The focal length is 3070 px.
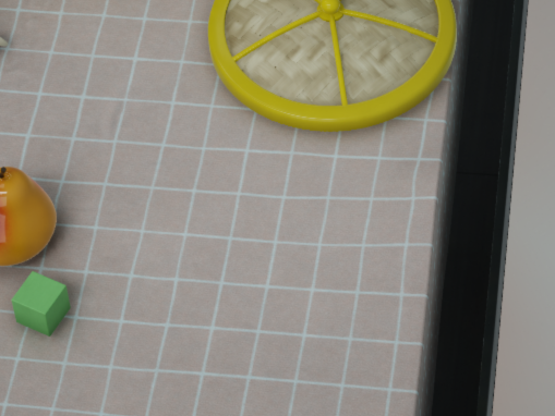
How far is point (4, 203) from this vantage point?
2548 mm

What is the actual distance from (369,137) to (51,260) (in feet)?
0.97

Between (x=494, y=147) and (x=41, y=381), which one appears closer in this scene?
(x=41, y=381)

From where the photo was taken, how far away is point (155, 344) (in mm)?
2539

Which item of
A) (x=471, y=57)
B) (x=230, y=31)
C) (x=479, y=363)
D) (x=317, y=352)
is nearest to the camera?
(x=317, y=352)

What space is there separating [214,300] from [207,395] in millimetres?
96

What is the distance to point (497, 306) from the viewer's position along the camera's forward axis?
11.096 feet

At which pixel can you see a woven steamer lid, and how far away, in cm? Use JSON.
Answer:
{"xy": [284, 23], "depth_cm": 270.1}

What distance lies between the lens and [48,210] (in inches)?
101.59

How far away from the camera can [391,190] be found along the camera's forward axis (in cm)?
261.3

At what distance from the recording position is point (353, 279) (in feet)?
8.41

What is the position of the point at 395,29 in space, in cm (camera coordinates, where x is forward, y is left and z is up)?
(269.3, -10.3, 15.6)

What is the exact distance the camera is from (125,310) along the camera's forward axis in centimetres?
256.2

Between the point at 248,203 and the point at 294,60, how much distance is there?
0.14 meters

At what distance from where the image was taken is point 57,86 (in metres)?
2.72

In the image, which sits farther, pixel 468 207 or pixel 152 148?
pixel 468 207

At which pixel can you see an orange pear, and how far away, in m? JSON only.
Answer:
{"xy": [7, 218], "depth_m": 2.554}

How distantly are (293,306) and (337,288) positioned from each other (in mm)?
40

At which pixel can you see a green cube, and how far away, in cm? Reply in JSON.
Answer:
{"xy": [44, 295], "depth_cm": 253.6}

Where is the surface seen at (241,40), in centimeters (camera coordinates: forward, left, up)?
(270.7, 3.2, 14.8)
